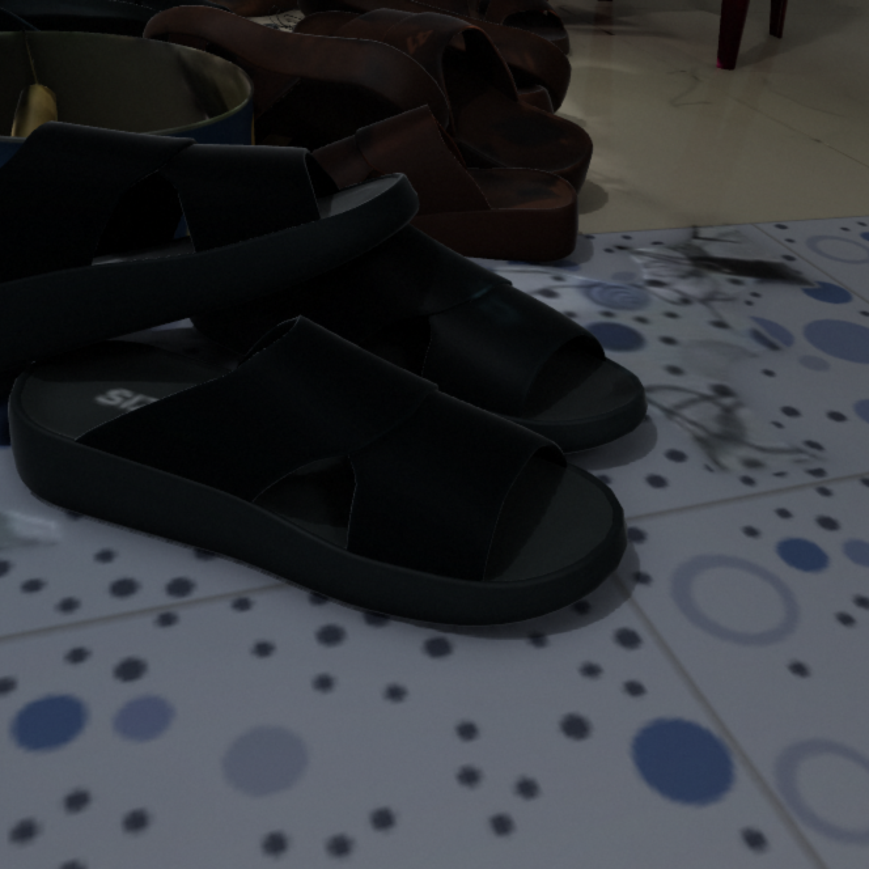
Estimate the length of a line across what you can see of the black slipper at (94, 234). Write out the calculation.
Real span ≈ 9.0 cm
Edges: (63, 123), (123, 334)
Span in pixels = √((123 - 63)² + (334 - 123)²) = 219 px
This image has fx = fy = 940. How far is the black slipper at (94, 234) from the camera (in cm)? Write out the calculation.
Depth = focal length · real span / span in pixels = 940 · 9.0 / 219 = 38.6 cm
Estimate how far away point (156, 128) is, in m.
0.699
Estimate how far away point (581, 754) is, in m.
0.313
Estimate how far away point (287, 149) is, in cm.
41.6
